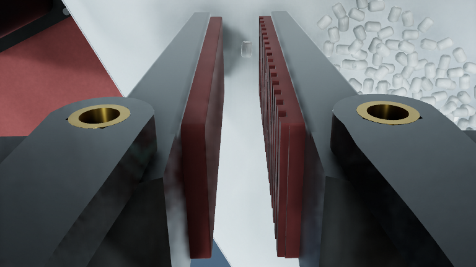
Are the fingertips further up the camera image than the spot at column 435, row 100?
Yes
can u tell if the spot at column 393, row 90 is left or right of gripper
Right
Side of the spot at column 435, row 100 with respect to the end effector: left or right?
Right
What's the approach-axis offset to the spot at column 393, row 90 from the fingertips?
0.3 inches
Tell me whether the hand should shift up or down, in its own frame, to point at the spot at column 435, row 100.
Down
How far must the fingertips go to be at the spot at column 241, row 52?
0.4 inches
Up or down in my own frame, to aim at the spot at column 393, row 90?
Down
